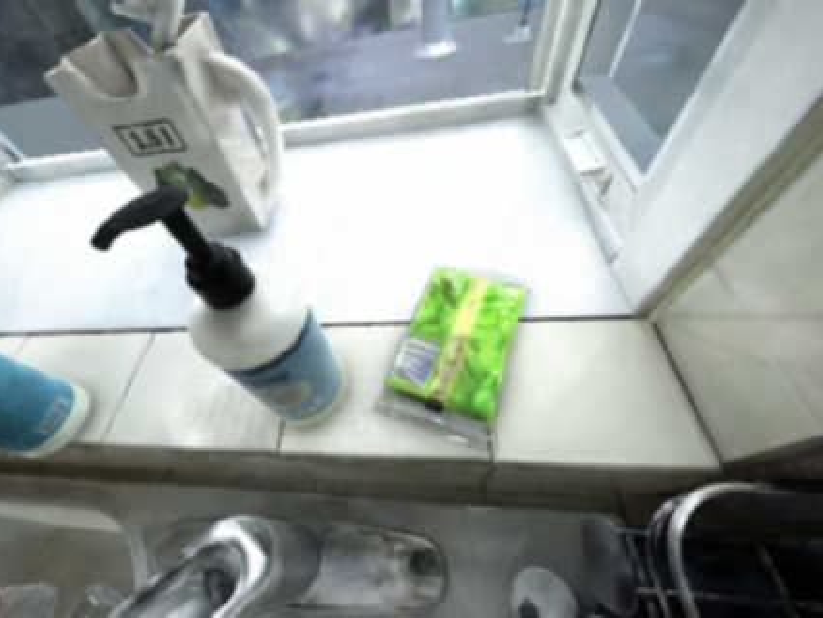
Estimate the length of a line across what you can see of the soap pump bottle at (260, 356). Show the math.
True size ~ 5.5 cm
Edge pixels: (231, 376), (316, 320)
Apparent size = sqrt((316 - 231)**2 + (376 - 320)**2) = 102 px
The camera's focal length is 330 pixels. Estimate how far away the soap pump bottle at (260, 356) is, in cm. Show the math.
Distance from the camera = focal length * true size / apparent size = 330 * 5.5 / 102 = 17.8 cm
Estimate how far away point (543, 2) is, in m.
0.355
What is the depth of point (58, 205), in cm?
51.0
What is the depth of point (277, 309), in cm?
16.6
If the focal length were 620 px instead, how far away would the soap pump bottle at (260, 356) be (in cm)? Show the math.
Distance from the camera = focal length * true size / apparent size = 620 * 5.5 / 102 = 33.4 cm
